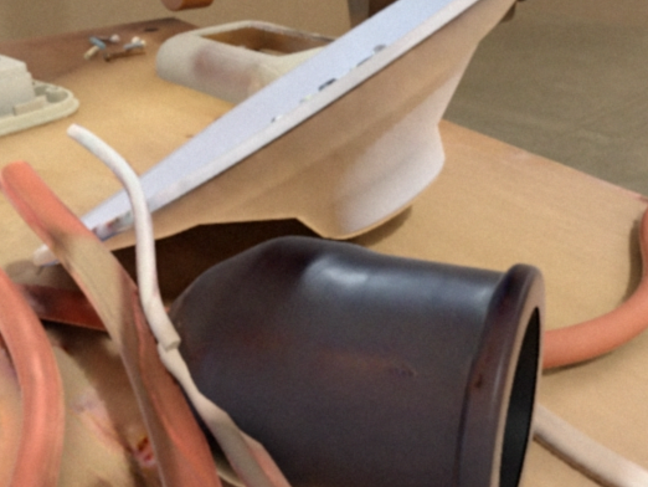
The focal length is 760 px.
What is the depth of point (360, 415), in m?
0.098
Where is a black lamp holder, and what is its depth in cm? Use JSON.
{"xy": [452, 396], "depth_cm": 9.5}
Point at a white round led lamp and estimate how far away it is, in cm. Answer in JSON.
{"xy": [272, 148], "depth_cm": 12.8}
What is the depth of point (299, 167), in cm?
14.8
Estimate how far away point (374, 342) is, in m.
0.100
